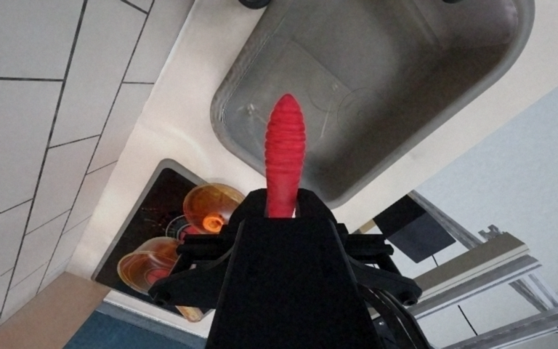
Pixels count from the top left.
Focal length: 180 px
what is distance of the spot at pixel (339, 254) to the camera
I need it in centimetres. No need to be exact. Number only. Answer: 4
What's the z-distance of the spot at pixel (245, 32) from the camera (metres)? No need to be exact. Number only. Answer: 0.14
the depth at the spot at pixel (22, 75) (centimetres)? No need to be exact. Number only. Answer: 8
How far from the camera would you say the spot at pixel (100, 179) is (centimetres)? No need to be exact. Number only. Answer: 19
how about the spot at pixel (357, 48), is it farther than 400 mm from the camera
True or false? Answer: false
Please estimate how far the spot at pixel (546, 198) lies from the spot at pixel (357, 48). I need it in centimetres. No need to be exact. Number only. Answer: 158
